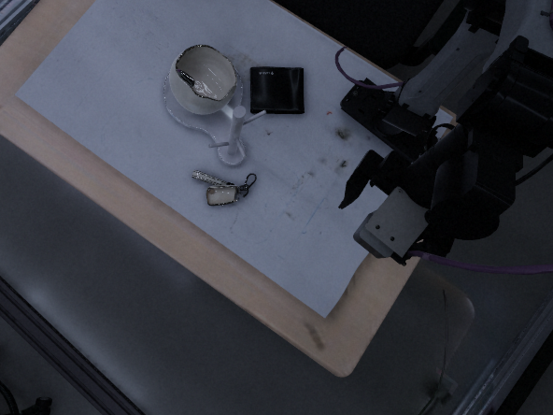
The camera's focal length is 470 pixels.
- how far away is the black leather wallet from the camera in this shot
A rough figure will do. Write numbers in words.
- Ninety-nine centimetres
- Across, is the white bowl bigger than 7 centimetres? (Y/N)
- Y
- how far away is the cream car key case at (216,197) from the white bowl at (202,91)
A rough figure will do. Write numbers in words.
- Twenty-three centimetres
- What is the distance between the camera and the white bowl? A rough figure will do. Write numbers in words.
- Ninety-eight centimetres
